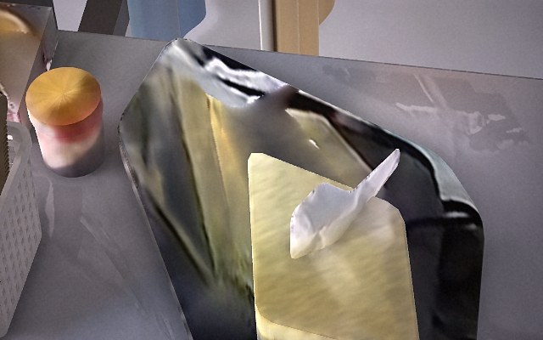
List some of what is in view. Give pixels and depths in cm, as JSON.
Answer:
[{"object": "jar", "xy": [82, 162], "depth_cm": 120.2}, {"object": "yellow tissue pack", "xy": [320, 284], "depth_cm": 105.8}]

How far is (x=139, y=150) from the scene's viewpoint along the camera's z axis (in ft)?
3.916

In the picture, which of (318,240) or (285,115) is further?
(285,115)

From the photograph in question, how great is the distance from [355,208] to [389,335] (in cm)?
9.8

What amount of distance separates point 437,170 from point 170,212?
0.199 meters

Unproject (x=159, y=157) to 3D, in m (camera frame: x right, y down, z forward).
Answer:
(-0.084, -0.009, 1.189)

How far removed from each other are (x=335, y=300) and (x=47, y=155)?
0.910 ft

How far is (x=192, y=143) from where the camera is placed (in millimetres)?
1196

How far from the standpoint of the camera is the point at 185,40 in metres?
1.258

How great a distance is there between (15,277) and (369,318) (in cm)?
26.1

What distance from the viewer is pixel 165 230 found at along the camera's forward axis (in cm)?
114.9

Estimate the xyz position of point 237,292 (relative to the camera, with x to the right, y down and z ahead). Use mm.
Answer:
(-24, 86, 1115)

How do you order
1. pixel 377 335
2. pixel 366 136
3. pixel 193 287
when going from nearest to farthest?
pixel 377 335 → pixel 193 287 → pixel 366 136

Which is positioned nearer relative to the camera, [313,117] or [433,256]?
[433,256]

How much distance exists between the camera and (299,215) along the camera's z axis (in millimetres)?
1038

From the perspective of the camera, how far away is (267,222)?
3.574 feet

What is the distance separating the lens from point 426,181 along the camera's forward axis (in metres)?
1.168

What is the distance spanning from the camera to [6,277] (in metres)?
1.101
